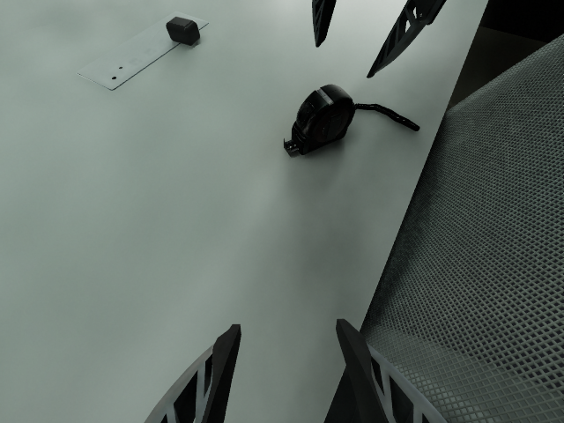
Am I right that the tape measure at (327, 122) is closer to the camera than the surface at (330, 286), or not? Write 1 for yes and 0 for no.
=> 0
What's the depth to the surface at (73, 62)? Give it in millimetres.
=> 467 millimetres.
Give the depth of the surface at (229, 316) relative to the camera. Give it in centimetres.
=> 24.9 centimetres from the camera.
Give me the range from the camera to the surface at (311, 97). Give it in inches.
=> Maybe 11.6 inches.
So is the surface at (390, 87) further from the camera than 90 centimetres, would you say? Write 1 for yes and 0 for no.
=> 0
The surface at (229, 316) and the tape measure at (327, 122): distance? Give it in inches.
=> roughly 11.1 inches
